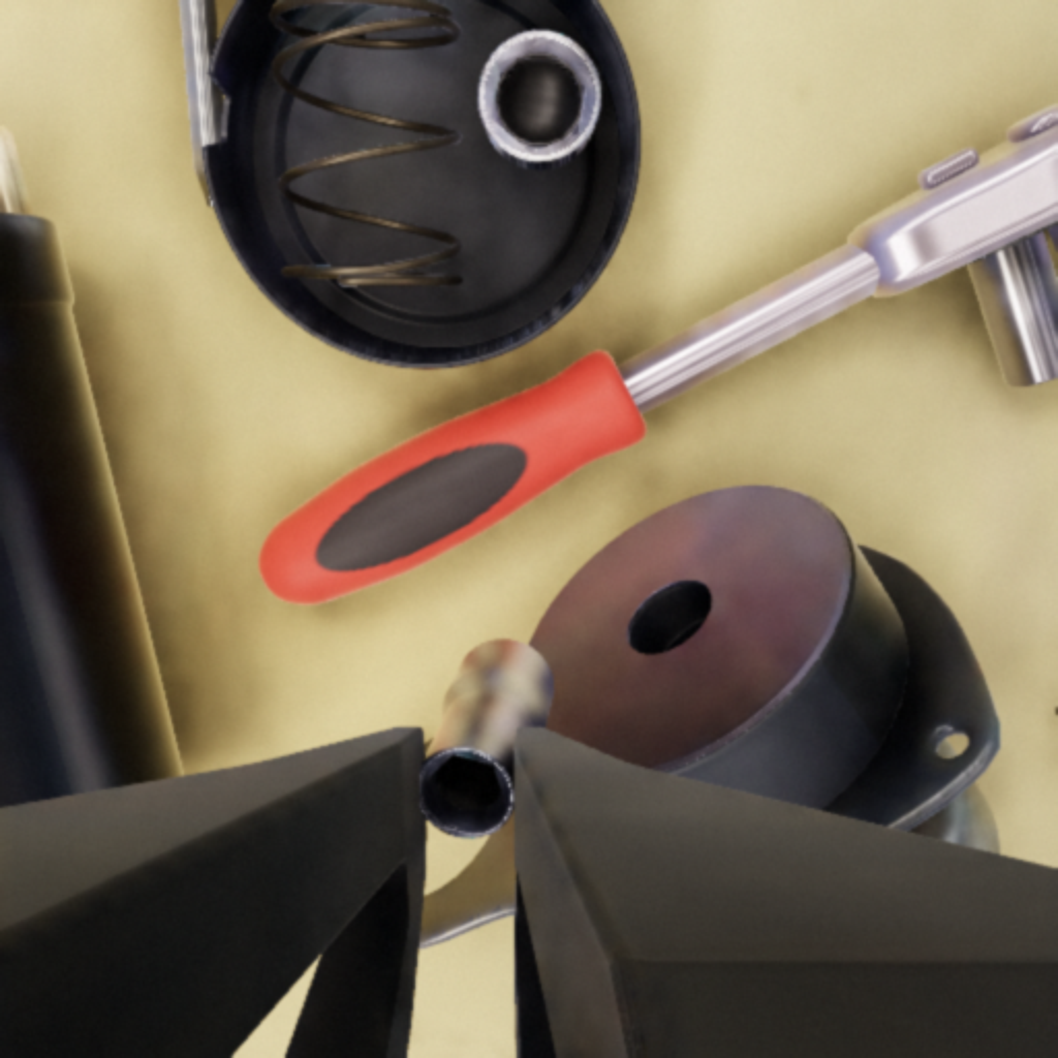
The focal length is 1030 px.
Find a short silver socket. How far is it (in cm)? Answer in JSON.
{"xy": [525, 87], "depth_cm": 15.2}
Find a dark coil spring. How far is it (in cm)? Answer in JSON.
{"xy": [447, 139], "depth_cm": 15.1}
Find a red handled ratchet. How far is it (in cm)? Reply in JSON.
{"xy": [982, 197], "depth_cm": 15.2}
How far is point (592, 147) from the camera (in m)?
0.170
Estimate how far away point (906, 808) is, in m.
0.127
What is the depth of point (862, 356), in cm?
18.1
